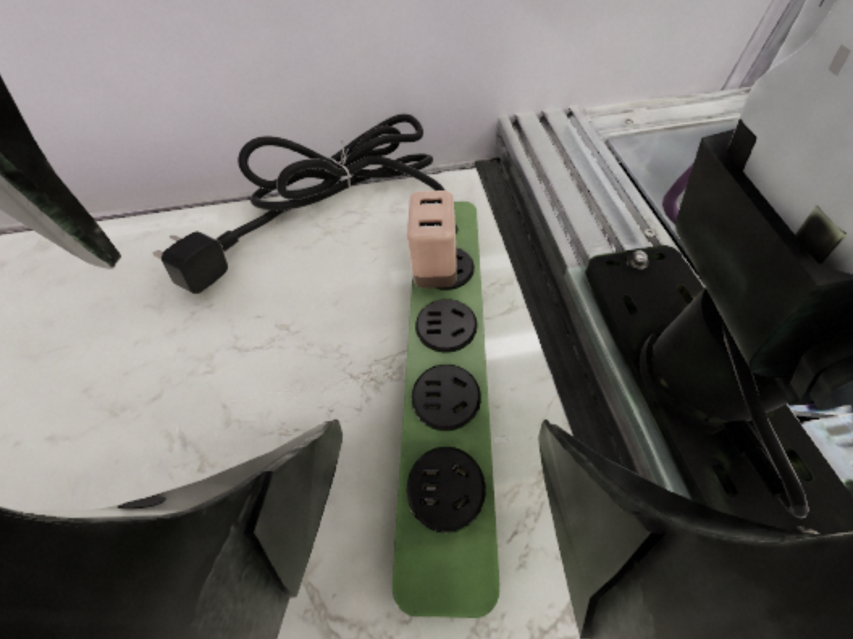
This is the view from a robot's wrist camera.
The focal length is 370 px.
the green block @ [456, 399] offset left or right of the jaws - 0.3 inches to the right
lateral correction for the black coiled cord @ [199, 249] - left
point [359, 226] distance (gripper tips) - 8.7 inches
